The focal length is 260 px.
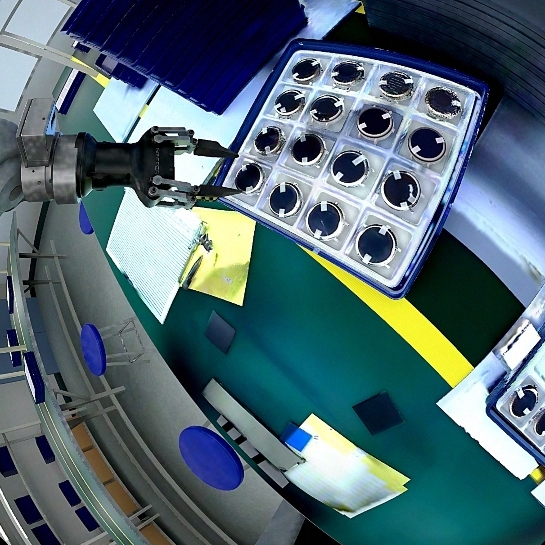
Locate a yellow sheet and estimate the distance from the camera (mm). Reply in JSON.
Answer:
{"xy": [215, 274], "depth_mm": 426}

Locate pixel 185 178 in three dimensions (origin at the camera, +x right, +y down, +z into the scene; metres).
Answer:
(-0.163, -0.174, 0.453)

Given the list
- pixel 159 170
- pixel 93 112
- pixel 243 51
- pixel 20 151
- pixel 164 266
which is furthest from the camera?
pixel 93 112

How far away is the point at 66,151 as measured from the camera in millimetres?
175

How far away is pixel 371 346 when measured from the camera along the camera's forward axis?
0.316 meters

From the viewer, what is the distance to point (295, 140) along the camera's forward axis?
11.85 inches

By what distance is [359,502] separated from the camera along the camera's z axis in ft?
1.011

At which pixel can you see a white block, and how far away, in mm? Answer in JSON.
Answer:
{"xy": [525, 332], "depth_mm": 200}

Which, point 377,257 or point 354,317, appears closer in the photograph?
point 377,257

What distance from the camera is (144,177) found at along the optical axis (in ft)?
0.790

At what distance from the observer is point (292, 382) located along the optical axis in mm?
368

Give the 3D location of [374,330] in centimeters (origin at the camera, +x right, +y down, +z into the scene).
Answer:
(12.9, 7.4, 31.4)

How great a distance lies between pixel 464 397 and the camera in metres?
0.252

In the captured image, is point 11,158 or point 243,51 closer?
point 11,158

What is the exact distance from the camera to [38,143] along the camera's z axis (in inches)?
5.13

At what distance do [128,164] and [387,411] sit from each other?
0.427 meters

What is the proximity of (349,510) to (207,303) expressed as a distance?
0.453 meters

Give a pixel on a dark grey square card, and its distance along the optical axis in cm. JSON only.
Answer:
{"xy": [213, 327], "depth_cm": 43.0}

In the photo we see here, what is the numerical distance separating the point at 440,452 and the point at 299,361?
0.849ft

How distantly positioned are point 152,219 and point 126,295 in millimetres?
200
